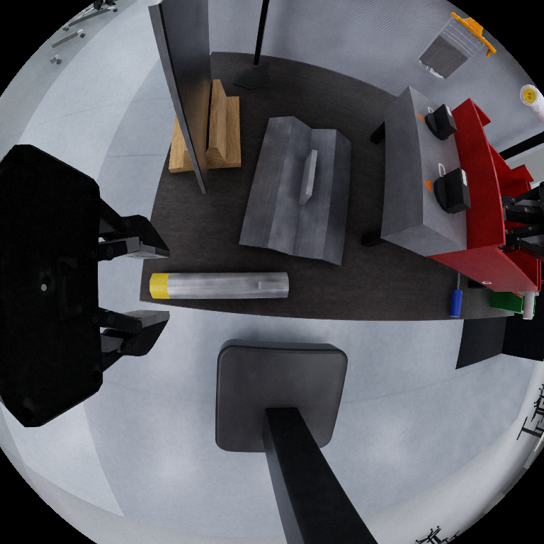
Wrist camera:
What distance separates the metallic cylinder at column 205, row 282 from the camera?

The depth is 19.3 centimetres.

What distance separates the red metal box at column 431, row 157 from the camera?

The depth is 14.5 centimetres.

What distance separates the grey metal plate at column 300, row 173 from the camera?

The depth is 23.2 centimetres.

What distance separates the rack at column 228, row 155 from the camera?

The depth is 21.7 centimetres.

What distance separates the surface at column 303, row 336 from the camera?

The depth is 109.9 centimetres.

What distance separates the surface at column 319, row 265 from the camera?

The depth is 23.5 centimetres.

